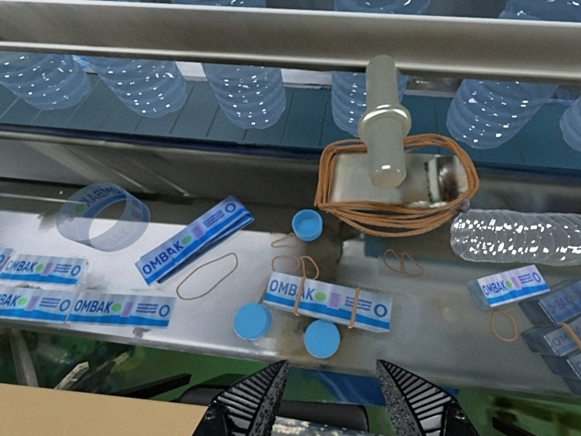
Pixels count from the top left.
Q1. Estimate the camera's range to the banded strip pack at pixel (313, 301).
[A] 20 centimetres [B] 14 centimetres
A1. A

Q2. Find which of the bottle at pixel (535, 240) and the label at pixel (54, 268) lies farther from the camera.
[A] the bottle [B] the label
A2. B

Q3. distance from camera to the blue strip at pixel (119, 238)?
[A] 95 centimetres [B] 64 centimetres [C] 43 centimetres [D] 29 centimetres
A3. D

Q4. Camera distance of the loose blue cap at pixel (317, 341)?
[A] 36 centimetres [B] 7 centimetres [C] 12 centimetres [D] 20 centimetres
A4. D

